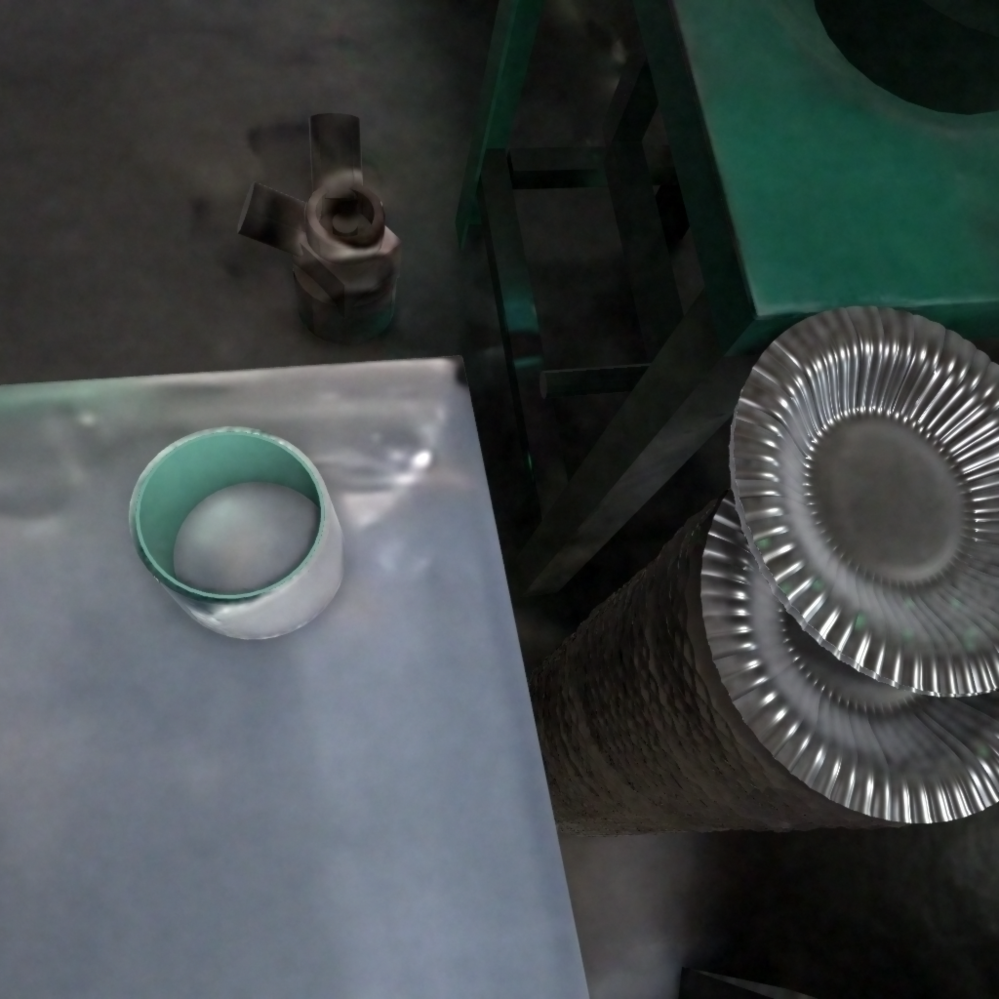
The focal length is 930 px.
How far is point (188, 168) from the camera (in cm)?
137.5
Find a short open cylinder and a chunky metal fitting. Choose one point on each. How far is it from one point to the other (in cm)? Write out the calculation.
Short open cylinder: at (222, 447), depth: about 40.0 cm
Chunky metal fitting: at (358, 280), depth: about 117.6 cm
Difference across the image: about 26.2 cm
Depth difference = 117.6 - 40.0 = 77.6 cm
Straight-line distance = sqrt(difference across the image^2 + depth difference^2) = sqrt(26.2^2 + 77.6^2) = 81.9 cm
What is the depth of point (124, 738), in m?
0.375
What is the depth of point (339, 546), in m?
0.407
